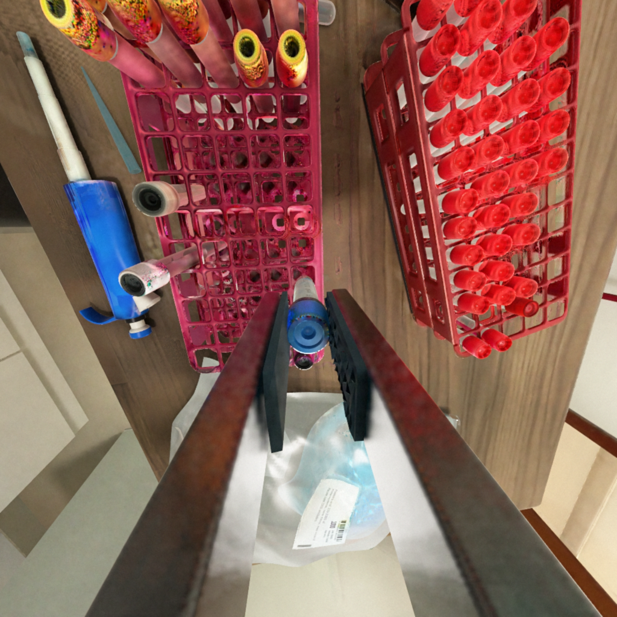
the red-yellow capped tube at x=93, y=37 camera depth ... 0.096m
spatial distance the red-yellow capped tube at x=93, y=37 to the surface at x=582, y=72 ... 0.360m
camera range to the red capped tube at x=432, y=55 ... 0.124m
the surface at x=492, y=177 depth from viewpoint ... 0.147m
